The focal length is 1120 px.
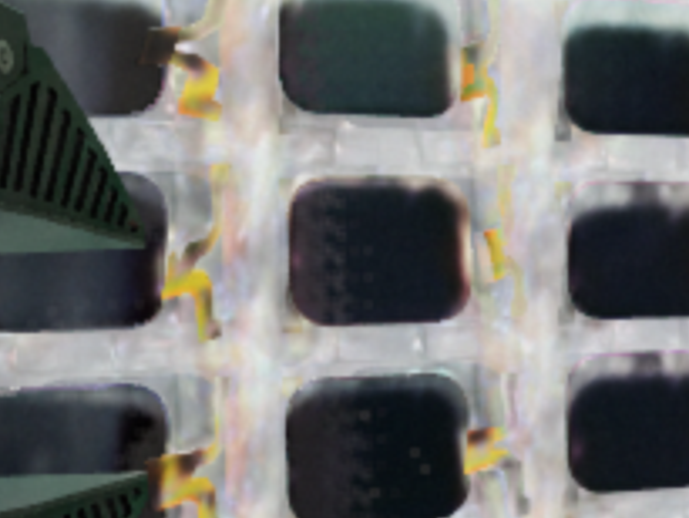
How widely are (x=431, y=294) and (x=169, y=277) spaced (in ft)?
0.20

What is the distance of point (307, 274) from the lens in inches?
10.76

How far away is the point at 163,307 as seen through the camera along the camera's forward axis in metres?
0.27

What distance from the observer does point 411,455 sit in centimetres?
27.5

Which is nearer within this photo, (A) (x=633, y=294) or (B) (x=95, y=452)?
(B) (x=95, y=452)

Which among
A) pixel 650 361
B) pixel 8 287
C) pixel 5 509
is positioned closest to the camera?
pixel 5 509

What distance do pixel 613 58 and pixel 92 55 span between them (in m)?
0.13

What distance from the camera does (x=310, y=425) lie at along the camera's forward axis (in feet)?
0.89

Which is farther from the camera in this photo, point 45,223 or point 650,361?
point 650,361

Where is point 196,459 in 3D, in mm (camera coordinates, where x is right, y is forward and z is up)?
(-33, 265, -46)

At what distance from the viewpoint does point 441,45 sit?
0.28 m

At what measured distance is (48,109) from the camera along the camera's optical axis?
17.9 centimetres

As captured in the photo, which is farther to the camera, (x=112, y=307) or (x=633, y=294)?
(x=633, y=294)

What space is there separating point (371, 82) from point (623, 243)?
0.08 meters

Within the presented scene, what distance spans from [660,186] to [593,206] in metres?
0.02

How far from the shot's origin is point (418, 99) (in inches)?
11.02

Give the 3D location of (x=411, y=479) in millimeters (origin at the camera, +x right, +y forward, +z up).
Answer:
(17, 275, -54)

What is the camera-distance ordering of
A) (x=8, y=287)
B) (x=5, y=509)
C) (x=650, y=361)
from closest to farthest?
(x=5, y=509) → (x=8, y=287) → (x=650, y=361)

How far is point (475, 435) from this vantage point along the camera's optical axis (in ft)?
0.91

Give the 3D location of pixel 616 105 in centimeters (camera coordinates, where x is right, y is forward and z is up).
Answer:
(7.1, 28.9, 4.0)

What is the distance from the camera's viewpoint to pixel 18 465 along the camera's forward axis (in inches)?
10.28

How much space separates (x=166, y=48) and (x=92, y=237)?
0.09 meters

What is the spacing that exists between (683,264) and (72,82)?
0.16 metres
